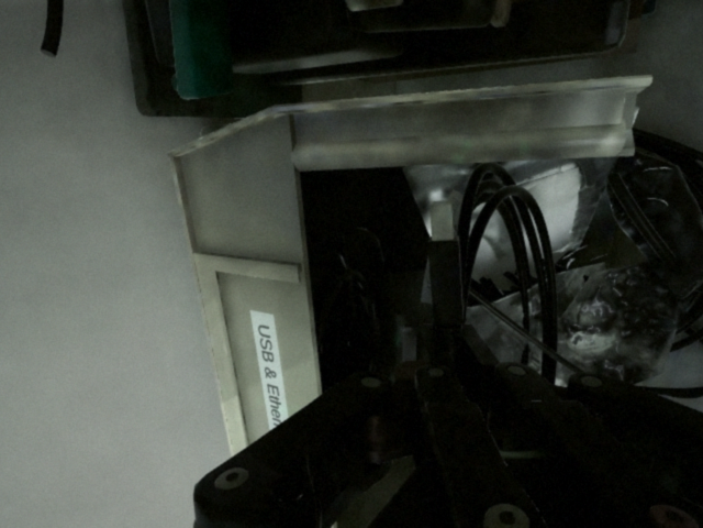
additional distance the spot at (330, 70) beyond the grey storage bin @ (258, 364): 3.8 centimeters
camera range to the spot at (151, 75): 17.8 centimeters
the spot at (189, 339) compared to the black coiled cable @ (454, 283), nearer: the black coiled cable @ (454, 283)
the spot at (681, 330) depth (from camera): 29.0 centimeters
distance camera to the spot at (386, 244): 25.0 centimeters
